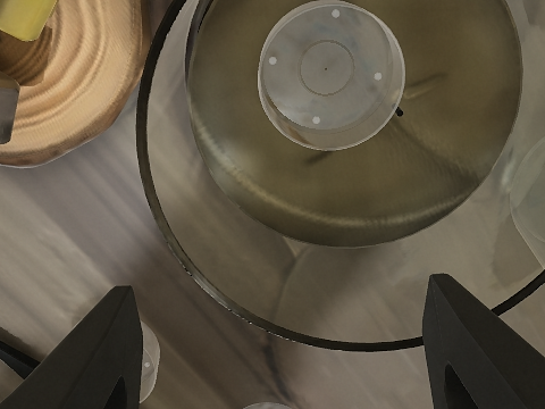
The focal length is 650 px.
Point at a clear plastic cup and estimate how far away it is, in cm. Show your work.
Pixel: (316, 35)
Endpoints: (257, 74), (405, 74)
Size in pixels = 405 − 257 = 148 px
Real size ≈ 3.9 cm
Distance = focal length × real size / size in pixels = 650 × 3.9 / 148 = 17.1 cm
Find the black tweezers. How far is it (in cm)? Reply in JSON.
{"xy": [25, 367], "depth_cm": 25.0}
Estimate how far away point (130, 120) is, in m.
0.222
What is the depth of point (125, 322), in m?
0.103
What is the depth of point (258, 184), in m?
0.190
